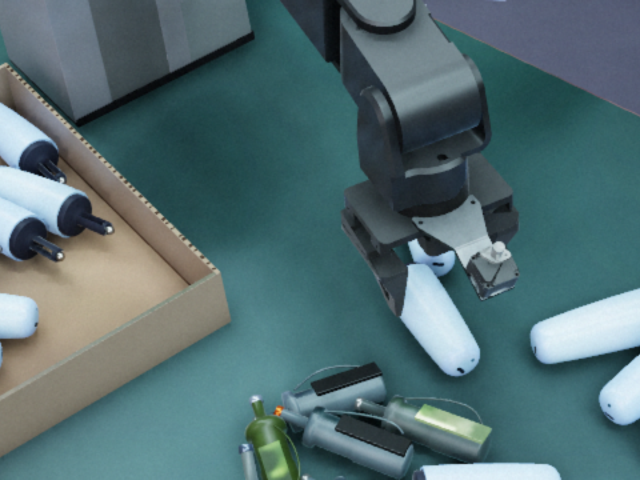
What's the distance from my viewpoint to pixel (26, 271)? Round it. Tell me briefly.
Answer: The camera is 4 ft from pixel (26, 271).
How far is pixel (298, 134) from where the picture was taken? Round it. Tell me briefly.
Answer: 5 ft.
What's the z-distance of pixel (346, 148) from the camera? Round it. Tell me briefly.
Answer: Its depth is about 4 ft.
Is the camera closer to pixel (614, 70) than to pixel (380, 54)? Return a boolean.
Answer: false
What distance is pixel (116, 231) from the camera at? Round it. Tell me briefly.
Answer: Its depth is about 4 ft.
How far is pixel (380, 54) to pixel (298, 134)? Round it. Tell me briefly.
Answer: Approximately 1 ft.
